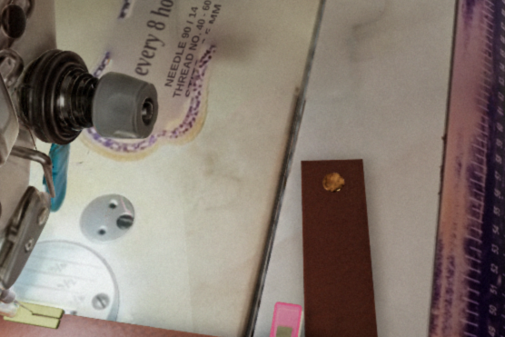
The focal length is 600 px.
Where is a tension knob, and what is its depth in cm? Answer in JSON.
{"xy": [107, 117], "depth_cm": 14.9}
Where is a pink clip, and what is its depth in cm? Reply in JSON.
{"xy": [292, 319], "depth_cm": 23.6}
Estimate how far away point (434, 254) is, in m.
0.270
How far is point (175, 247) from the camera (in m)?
0.267
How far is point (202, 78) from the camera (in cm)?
30.9
